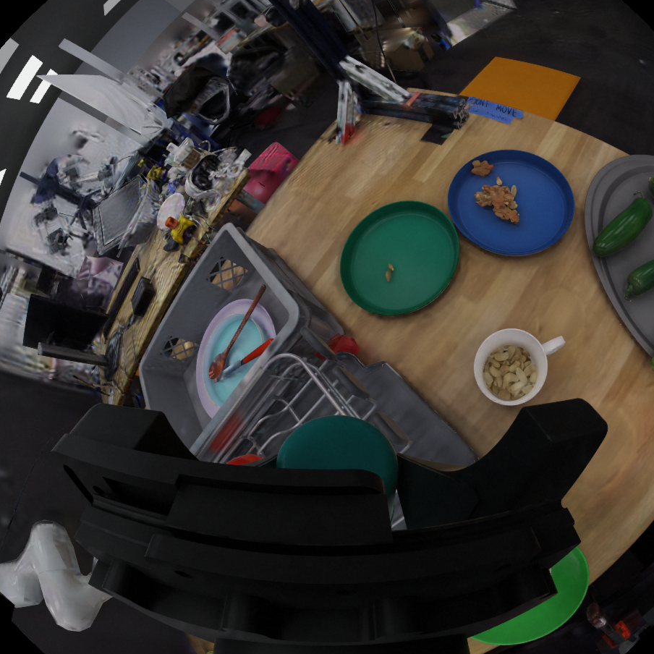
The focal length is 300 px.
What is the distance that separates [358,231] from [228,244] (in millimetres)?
245

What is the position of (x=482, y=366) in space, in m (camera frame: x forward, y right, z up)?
(0.298, 0.171, -0.043)

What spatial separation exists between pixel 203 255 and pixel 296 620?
0.576 m

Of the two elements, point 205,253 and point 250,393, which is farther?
point 205,253

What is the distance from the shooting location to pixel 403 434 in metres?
0.263

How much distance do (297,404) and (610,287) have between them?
458 millimetres

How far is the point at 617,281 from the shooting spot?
242 millimetres

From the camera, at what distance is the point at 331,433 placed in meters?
0.137

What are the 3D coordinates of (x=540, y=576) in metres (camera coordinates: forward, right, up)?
(0.024, 0.030, -0.035)

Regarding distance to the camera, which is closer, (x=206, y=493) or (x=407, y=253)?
(x=206, y=493)

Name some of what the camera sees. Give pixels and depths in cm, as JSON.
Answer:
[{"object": "green plate", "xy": [425, 244], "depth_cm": 40.8}]

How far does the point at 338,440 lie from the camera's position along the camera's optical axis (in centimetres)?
13.4

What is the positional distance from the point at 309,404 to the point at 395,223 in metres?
0.305

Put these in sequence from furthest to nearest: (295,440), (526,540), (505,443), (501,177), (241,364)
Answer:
(241,364), (501,177), (295,440), (505,443), (526,540)

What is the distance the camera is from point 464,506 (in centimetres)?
6.6

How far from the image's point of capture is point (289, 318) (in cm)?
35.7

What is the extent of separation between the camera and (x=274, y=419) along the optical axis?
17.68 inches

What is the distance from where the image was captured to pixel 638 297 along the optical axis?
22.2 cm
